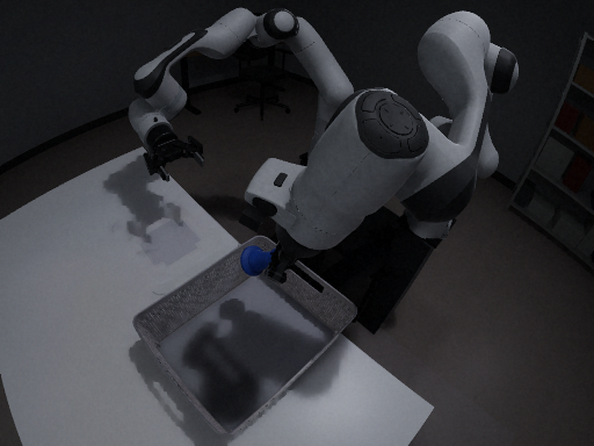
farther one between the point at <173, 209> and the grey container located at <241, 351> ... the point at <173, 209>
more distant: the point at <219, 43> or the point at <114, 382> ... the point at <219, 43>
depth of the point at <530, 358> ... 128.6 cm
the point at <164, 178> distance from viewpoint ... 61.4 cm
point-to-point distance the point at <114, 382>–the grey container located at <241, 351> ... 29.5 cm
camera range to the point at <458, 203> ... 28.7 cm
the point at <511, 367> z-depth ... 125.6 cm
